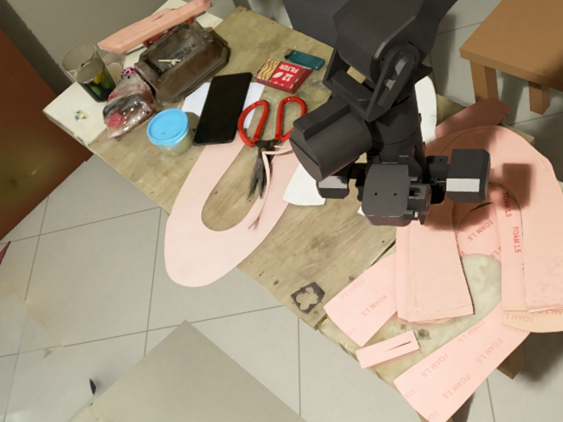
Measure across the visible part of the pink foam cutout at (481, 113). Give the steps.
Physical size ~ 10.2 cm
Edges: (441, 123), (511, 107)
Size in the image = sqrt((511 - 441)**2 + (123 - 107)**2) = 72 px
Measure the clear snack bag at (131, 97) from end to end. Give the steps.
Physical size ~ 10.4 cm
Edges: (102, 120), (148, 85)
Size in the image = sqrt((148 - 102)**2 + (120 - 85)**2) = 58 px
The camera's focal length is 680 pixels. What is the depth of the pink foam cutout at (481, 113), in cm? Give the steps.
Distance = focal length * physical size / size in the image = 680 * 10.2 / 72 = 96.3 cm
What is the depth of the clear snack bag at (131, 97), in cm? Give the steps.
Distance = focal length * physical size / size in the image = 680 * 10.4 / 58 = 121.9 cm
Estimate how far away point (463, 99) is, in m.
1.842
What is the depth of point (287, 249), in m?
0.995
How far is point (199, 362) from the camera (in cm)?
167.5
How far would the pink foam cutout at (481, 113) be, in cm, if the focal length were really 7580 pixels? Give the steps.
Distance = focal length * physical size / size in the image = 7580 * 10.2 / 72 = 1073.8 cm
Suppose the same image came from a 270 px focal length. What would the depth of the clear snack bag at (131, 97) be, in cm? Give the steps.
Distance = focal length * physical size / size in the image = 270 * 10.4 / 58 = 48.4 cm
